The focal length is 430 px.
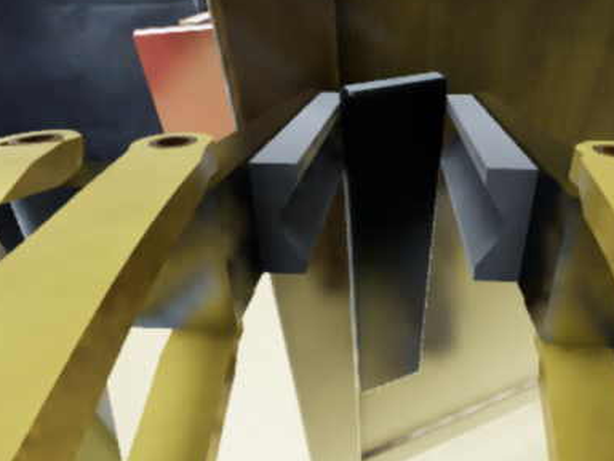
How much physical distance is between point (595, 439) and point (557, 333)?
1.5 cm

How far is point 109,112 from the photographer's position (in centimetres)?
121.8

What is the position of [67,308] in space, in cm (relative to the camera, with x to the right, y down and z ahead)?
(-1.3, 0.4, 2.6)

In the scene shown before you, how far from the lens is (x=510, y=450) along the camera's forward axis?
0.388 m

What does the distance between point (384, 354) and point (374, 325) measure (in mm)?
21

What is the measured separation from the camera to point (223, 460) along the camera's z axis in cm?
42.9

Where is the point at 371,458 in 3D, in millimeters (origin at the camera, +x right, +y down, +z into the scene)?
(48, 161, 302)

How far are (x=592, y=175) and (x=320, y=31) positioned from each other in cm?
10.2

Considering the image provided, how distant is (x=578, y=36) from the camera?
151mm

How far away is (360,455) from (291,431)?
0.496 ft

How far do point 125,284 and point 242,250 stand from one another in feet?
0.119

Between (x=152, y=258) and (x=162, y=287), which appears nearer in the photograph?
(x=152, y=258)

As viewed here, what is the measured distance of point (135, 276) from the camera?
3.2 centimetres

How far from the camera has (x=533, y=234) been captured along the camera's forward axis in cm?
6.0

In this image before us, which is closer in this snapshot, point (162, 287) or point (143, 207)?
point (143, 207)

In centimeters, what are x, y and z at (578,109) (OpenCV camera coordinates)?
(12.2, -5.4, 17.2)

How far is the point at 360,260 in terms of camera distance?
136mm

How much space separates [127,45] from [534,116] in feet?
3.898

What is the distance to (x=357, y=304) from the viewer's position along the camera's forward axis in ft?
0.489

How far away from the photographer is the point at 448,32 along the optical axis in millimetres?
138
